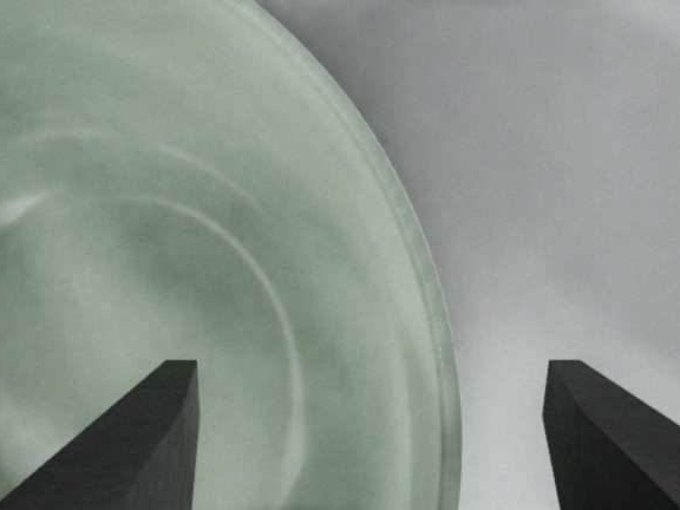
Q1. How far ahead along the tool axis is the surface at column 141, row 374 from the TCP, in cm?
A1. Still 4.7 centimetres.

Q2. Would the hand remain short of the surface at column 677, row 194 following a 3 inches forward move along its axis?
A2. No.

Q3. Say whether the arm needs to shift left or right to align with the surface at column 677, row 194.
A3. Confirmed: right.

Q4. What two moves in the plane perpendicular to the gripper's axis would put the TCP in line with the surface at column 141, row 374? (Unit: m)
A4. You'd move 0.038 metres to the left and 0.027 metres down.

